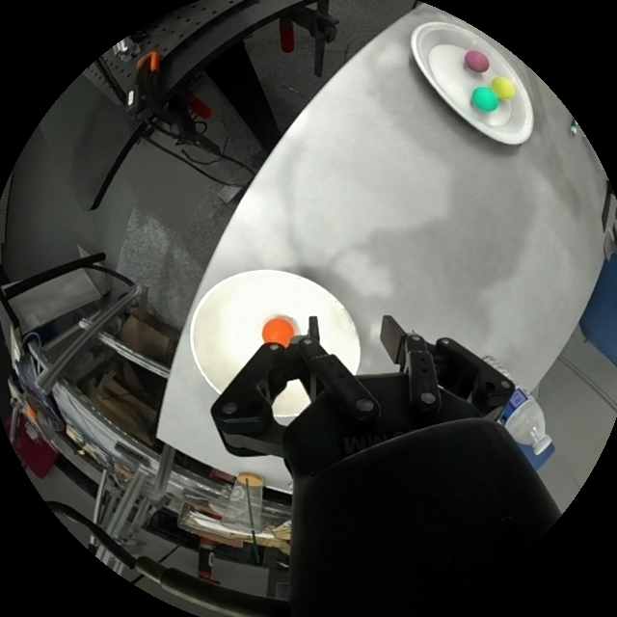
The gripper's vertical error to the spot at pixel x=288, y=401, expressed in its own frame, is 5 in down.
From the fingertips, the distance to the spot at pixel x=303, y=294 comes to 4 in.
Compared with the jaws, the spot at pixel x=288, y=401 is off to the left.
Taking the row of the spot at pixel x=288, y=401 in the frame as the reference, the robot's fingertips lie above it.
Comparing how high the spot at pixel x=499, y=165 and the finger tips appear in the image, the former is higher.
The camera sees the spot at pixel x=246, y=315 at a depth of 11 in.
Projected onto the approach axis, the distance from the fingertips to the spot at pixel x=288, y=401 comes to 2 in.
